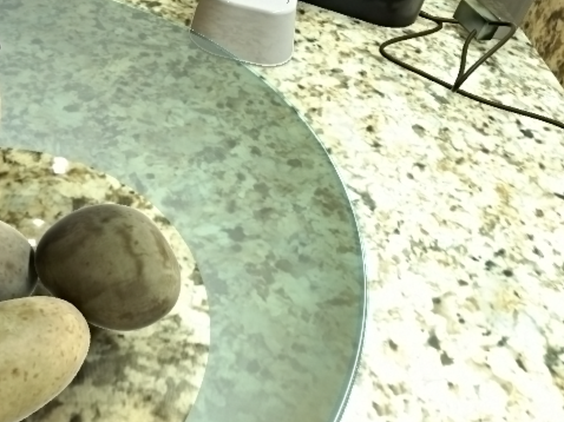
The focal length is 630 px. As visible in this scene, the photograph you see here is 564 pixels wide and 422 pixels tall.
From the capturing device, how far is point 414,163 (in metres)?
0.443

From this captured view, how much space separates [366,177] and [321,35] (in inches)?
6.67

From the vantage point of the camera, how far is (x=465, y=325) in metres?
0.353

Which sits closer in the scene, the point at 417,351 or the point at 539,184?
the point at 417,351

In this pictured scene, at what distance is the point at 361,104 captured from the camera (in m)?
0.477

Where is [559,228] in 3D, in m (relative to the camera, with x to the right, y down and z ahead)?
(0.185, 0.012, 0.433)

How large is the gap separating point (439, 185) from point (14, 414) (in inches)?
12.11

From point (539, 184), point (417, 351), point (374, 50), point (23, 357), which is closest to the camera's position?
point (23, 357)

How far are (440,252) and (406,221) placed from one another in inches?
1.15

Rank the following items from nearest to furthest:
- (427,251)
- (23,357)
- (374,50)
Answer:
1. (23,357)
2. (427,251)
3. (374,50)

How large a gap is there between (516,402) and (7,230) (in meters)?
0.262

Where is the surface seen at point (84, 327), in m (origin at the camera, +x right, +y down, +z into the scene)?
(-0.080, 0.047, 0.247)

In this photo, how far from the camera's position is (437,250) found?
1.275 feet

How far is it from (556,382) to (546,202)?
15.0cm

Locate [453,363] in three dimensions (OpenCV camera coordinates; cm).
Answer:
(9.0, 8.0, 33.3)

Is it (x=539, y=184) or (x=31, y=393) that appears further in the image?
(x=539, y=184)

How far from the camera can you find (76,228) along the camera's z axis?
0.261 metres

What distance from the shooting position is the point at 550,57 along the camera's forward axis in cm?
58.6

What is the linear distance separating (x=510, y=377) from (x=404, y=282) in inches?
2.91

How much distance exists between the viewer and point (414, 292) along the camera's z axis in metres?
0.360

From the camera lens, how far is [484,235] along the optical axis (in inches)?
16.10

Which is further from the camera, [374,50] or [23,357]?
[374,50]

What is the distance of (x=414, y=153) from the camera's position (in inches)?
17.74
